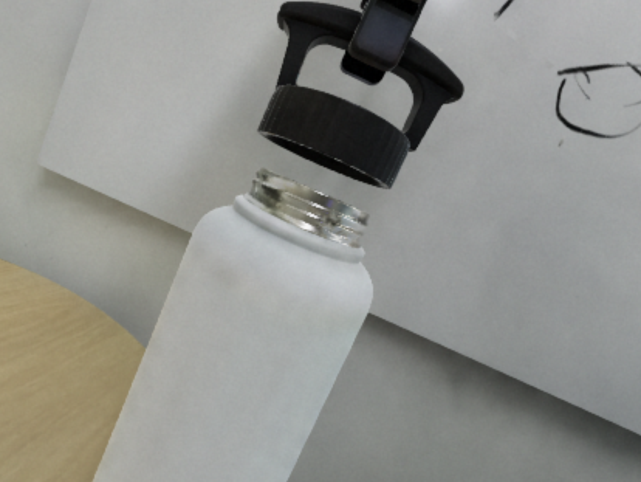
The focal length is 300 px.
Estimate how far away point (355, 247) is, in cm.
13.0
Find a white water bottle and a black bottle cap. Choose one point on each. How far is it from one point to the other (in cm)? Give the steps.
White water bottle: at (279, 358), depth ≈ 10.8 cm
Black bottle cap: at (322, 143), depth ≈ 11.2 cm
Difference in the image plane ≈ 8.0 cm
Depth difference = 11.2 - 10.8 = 0.4 cm
Straight-line distance = sqrt(difference in the image plane^2 + depth difference^2) = sqrt(8.0^2 + 0.4^2) = 8.0 cm
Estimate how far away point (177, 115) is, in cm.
34.3
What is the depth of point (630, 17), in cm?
29.8
